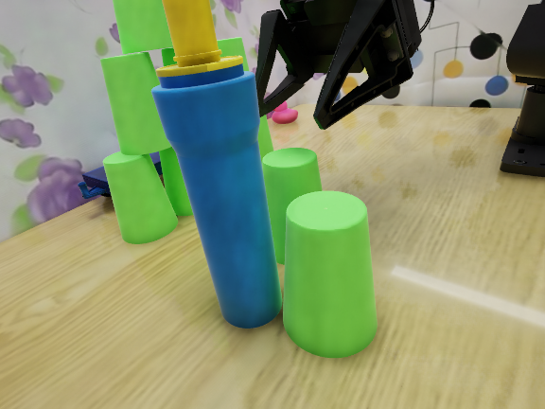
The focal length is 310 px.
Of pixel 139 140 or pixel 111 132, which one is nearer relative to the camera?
pixel 139 140

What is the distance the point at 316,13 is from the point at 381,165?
0.765ft

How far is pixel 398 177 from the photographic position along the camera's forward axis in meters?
0.39

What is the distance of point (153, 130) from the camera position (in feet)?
0.95

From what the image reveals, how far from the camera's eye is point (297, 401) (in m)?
0.17

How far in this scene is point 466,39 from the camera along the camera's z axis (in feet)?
1.86

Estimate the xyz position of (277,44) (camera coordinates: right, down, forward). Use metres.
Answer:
(0.004, -0.130, 0.256)

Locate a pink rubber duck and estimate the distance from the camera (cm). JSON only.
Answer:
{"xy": [280, 115], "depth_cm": 64.1}

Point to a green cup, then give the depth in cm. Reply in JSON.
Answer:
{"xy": [144, 188], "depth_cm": 29.7}

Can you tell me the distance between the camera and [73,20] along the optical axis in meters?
0.38

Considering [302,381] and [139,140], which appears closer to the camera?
[302,381]

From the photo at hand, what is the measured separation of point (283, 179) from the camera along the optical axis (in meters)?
0.23

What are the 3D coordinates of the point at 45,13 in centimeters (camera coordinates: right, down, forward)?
(-26.9, -22.6, 35.7)

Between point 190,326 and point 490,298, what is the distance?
0.664 feet

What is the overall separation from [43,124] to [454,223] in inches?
18.32

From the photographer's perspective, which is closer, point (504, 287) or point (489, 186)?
point (504, 287)

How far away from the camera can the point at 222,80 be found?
140mm

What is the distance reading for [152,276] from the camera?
26.7 centimetres

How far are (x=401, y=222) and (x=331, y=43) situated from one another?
0.561ft
